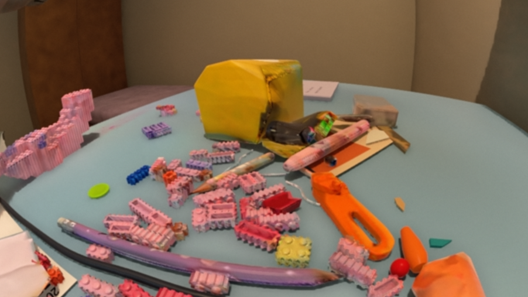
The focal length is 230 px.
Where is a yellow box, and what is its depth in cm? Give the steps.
Position in the image: (230, 114)
Edges: (248, 59), (248, 143)
Size in pixels = 143 - 59 = 84 px
Real size ≈ 7.7 cm
Depth = focal length * real size / size in pixels = 230 * 7.7 / 84 = 21.1 cm
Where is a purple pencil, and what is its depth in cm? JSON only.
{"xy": [317, 279], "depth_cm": 8.3}
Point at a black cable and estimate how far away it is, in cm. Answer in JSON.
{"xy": [105, 267], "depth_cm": 8.3}
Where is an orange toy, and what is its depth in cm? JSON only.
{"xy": [434, 288], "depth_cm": 5.8}
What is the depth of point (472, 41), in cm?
48.5
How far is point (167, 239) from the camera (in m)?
0.104
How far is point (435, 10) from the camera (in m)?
0.793
